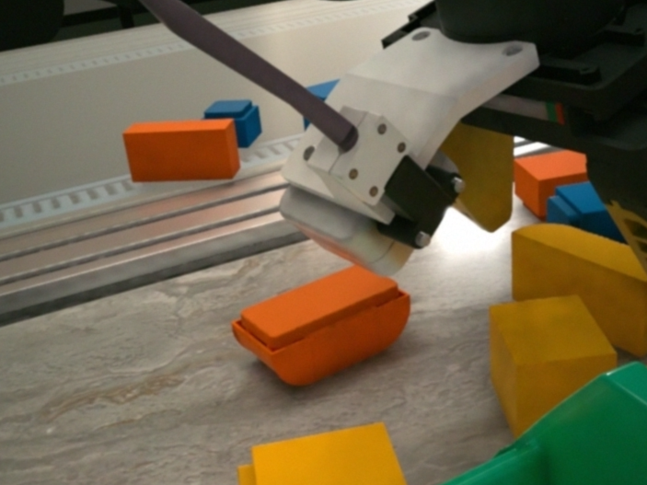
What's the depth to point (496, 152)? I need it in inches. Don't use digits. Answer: Fourteen inches.
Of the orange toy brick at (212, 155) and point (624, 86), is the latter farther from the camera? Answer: Nope.
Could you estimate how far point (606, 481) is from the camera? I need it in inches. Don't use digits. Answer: Eight inches.
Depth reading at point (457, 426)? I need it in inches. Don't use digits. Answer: Twelve inches.
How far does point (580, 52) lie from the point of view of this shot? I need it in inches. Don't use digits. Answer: Ten inches.
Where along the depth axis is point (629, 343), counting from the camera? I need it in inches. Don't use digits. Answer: Thirteen inches.
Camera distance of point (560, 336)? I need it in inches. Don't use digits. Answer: Eleven inches.
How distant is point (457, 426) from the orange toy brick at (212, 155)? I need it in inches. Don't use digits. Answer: Eleven inches.
